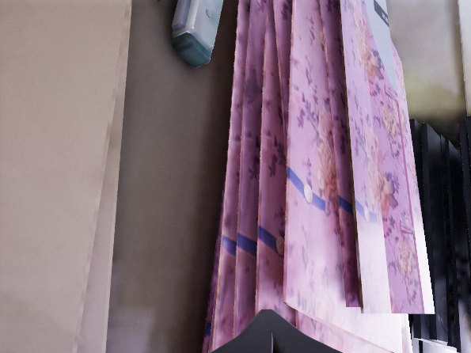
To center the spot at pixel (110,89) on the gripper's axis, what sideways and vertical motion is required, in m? left 0.072 meters and up 0.074 meters
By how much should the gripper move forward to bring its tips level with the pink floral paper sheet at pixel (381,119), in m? 0.281 meters
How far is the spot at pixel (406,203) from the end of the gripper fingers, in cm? 30.7 centimeters
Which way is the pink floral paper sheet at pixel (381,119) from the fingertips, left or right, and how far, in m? right 0.126 meters
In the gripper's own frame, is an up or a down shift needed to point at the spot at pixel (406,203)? down
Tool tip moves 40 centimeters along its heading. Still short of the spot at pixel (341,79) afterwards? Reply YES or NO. NO
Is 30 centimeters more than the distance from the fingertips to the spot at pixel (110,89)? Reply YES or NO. YES
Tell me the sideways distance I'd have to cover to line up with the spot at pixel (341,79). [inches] right 3.0 inches
